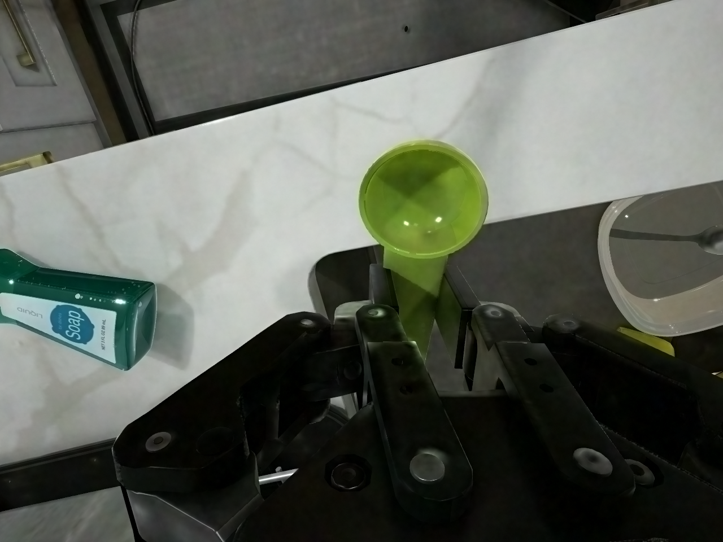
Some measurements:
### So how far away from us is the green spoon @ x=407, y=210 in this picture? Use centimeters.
Estimated at 15.9 centimeters.

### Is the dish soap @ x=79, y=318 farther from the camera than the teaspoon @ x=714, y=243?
no

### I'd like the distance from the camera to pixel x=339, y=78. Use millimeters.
About 1084 millimeters from the camera.

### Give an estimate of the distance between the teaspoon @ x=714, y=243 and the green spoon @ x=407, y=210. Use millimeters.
Close to 445 millimeters.

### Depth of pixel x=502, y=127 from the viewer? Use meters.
Approximately 0.219 meters.

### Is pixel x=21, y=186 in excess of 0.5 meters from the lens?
no

